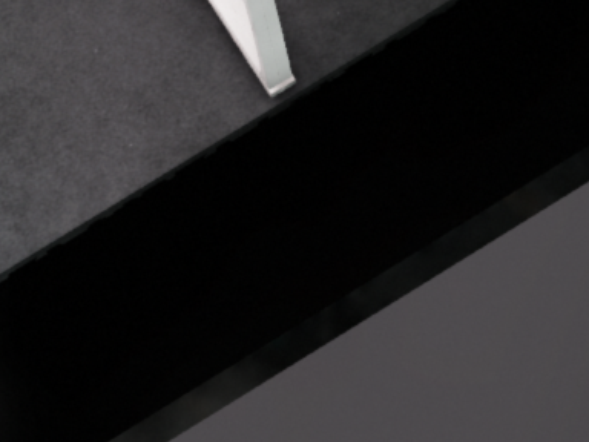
The distance from the camera to point (9, 286) is 431 cm.
Point (299, 37) has a depth from the camera of 433 cm.
The picture puts point (221, 209) at a depth of 448 cm.
